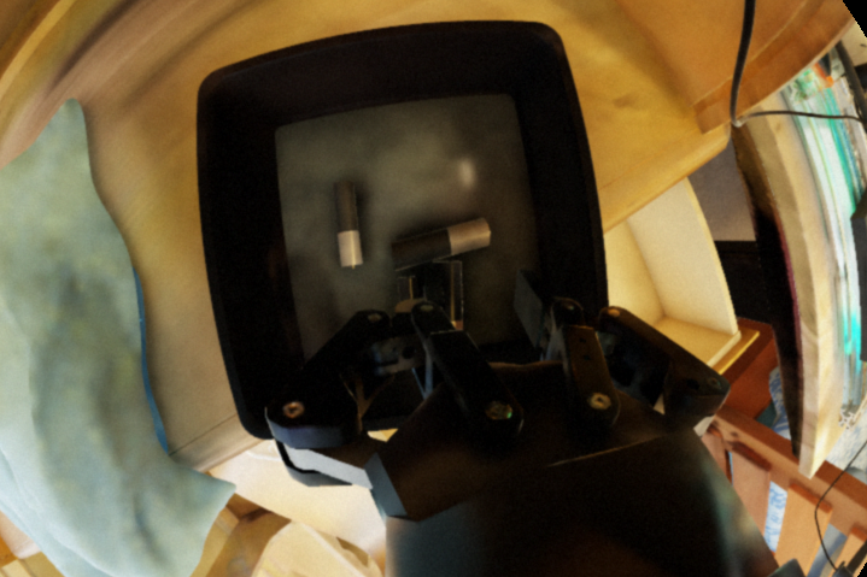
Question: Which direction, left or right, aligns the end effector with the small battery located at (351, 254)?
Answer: left

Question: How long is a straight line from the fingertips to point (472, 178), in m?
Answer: 0.057 metres

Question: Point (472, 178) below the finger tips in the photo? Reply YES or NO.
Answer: NO

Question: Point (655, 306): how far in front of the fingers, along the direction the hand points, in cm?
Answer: 15.1 centimetres

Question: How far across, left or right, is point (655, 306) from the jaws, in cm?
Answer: right 25.1 centimetres

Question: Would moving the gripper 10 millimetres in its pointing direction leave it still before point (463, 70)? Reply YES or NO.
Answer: YES

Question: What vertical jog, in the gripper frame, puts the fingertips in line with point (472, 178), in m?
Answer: up 0.049 metres

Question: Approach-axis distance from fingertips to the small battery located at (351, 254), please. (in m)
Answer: 0.006 metres

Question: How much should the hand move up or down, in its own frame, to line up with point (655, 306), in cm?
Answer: down 9.5 centimetres

